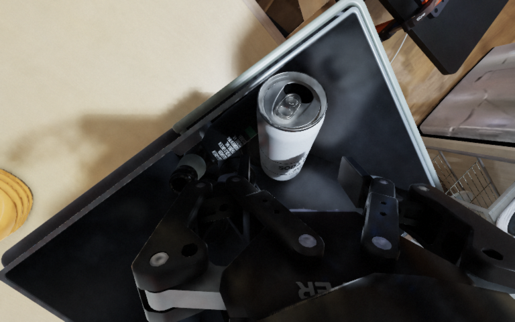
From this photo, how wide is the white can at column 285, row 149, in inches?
2.0 in
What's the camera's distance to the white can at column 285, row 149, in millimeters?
185 mm
